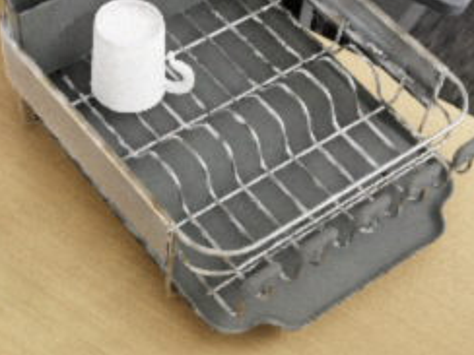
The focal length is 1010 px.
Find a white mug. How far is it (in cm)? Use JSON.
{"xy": [115, 66], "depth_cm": 92.5}
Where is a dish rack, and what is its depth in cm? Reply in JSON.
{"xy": [232, 175], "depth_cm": 96.4}
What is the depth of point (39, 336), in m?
0.890
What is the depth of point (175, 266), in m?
0.905
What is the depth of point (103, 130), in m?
0.977
